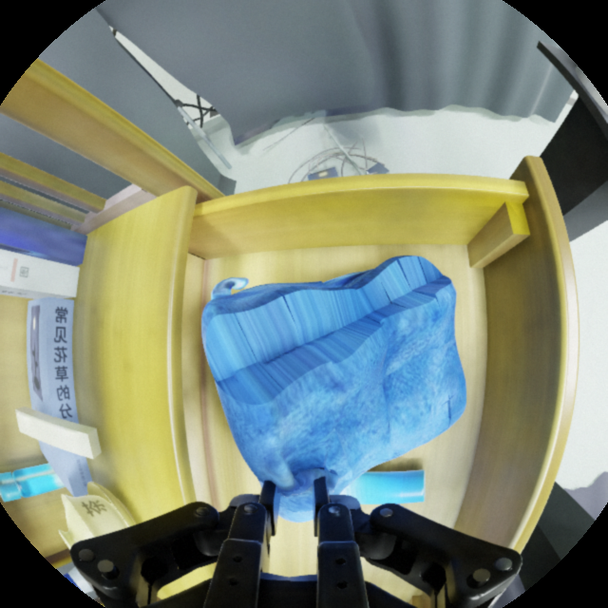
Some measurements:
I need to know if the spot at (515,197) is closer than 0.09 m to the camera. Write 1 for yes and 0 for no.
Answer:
0
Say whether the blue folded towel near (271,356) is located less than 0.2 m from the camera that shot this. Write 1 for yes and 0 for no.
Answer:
1
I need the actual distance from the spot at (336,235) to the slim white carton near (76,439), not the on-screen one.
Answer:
0.338 m
